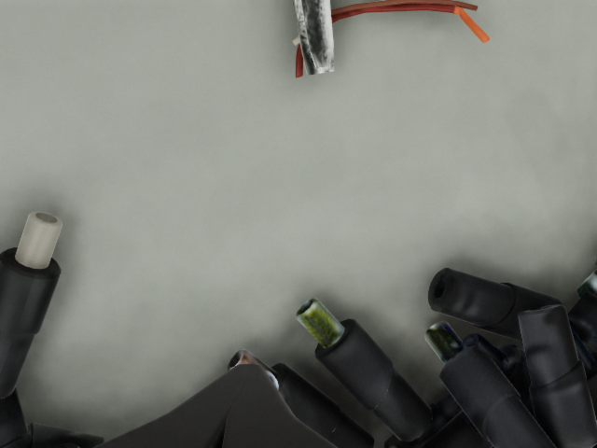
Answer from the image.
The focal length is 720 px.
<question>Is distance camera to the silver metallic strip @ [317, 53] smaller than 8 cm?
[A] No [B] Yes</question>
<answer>A</answer>
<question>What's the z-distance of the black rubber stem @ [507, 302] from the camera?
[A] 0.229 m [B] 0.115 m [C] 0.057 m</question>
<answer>A</answer>
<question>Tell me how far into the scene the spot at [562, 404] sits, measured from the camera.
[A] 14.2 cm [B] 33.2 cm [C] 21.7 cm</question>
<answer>C</answer>
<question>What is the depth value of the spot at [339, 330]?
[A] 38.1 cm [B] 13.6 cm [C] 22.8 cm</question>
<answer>C</answer>
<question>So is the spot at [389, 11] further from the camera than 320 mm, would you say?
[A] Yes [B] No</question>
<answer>B</answer>
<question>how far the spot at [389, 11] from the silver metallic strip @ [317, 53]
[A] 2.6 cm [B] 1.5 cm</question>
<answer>A</answer>
